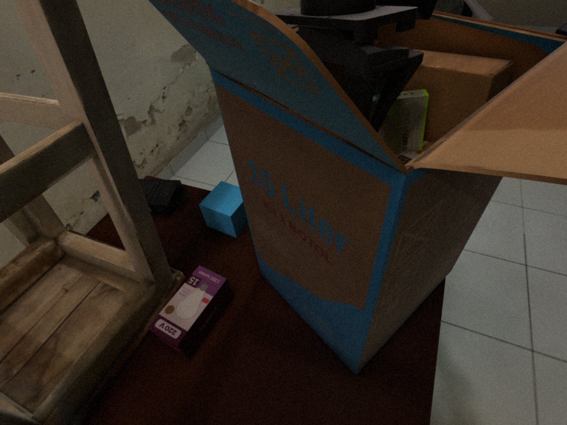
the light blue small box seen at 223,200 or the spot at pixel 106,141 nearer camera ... The spot at pixel 106,141
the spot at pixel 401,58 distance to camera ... 8.9 in
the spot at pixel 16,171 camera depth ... 12.6 in
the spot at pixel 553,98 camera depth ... 8.5 in
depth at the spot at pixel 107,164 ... 16.0 in
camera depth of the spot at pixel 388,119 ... 15.6 in
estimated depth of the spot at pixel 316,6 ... 8.9 in
